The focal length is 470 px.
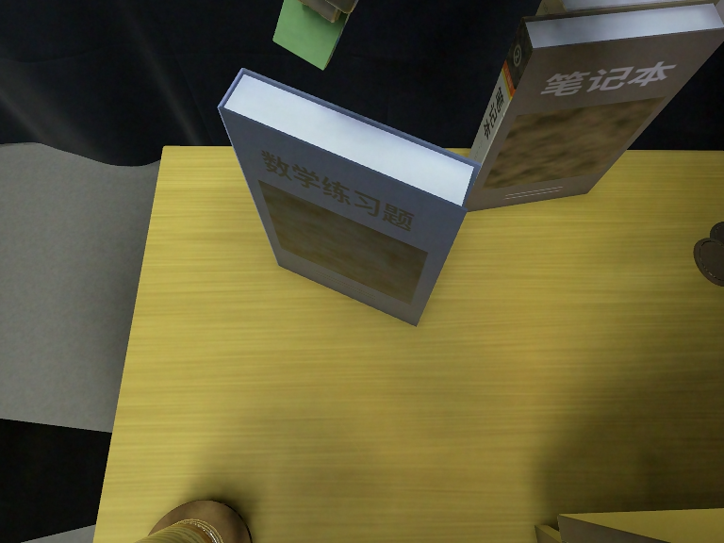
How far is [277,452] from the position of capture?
44.5cm

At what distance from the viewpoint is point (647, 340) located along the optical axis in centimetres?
49.6

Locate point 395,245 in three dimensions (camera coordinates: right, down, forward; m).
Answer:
(0.025, -0.019, 0.349)

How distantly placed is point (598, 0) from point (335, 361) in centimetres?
38.5

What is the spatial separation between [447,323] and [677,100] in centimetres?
64.1

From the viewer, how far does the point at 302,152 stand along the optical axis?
292 millimetres

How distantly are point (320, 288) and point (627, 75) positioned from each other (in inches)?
13.43

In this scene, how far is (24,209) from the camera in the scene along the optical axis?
4.532ft

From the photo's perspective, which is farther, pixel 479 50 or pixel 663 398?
pixel 479 50

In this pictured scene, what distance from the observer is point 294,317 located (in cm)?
49.6

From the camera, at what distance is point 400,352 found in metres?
0.485

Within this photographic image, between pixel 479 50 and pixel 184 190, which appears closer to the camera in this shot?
pixel 184 190

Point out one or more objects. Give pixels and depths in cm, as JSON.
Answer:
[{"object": "brown book", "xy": [535, 129], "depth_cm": 41.9}]

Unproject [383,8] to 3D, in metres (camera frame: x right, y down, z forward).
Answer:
(0.042, -0.521, 0.923)

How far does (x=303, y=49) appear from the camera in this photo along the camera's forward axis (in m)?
0.185

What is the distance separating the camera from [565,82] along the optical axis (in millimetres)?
367

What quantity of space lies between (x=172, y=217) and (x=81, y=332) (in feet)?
3.000

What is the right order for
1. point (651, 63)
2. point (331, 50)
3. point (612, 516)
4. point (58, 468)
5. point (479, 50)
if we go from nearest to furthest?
1. point (331, 50)
2. point (612, 516)
3. point (651, 63)
4. point (58, 468)
5. point (479, 50)
